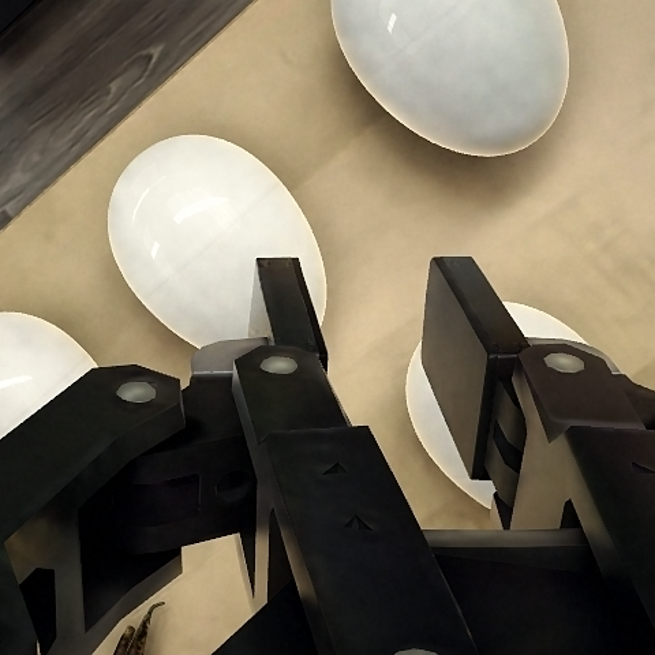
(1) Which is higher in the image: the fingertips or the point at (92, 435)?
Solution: the fingertips
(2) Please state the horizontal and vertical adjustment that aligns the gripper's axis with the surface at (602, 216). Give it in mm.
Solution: 73mm right, 10mm down
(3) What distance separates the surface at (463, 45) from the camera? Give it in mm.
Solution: 202mm
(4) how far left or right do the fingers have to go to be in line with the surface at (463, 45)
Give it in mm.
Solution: 27mm right
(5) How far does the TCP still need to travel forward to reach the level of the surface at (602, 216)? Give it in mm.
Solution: 74mm
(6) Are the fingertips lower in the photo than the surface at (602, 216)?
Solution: yes
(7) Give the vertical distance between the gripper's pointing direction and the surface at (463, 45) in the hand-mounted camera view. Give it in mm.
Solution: 36mm up
